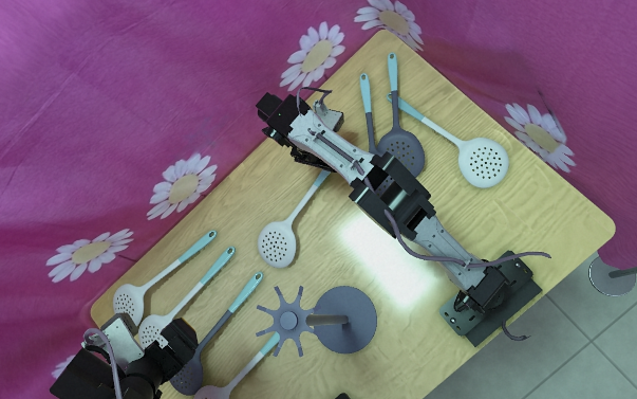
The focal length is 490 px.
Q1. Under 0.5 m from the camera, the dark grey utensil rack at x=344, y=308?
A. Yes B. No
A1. B. No

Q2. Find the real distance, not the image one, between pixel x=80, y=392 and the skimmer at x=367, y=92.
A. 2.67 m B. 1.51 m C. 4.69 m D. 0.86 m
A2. D. 0.86 m

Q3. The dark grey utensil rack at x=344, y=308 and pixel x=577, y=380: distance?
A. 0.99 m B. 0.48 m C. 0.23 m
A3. A. 0.99 m

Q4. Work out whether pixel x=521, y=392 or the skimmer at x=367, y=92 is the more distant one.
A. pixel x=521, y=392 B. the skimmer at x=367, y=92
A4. A. pixel x=521, y=392

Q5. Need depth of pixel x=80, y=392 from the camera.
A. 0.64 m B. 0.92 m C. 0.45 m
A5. A. 0.64 m

